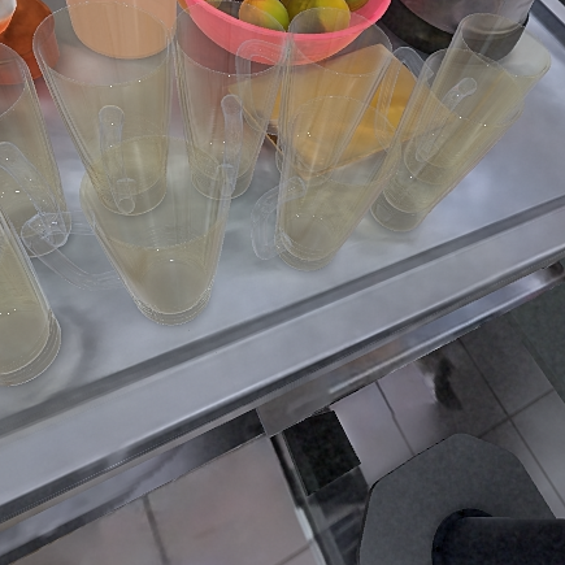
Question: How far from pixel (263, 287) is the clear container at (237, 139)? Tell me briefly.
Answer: Close to 0.155 m.

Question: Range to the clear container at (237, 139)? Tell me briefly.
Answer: 0.311 m, roughly.

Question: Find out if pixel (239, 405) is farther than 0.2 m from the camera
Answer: yes

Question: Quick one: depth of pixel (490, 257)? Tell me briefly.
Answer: It's 0.459 m away.

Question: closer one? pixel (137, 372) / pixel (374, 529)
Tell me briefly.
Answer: Looks like pixel (137, 372).

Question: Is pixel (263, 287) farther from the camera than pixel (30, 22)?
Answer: no

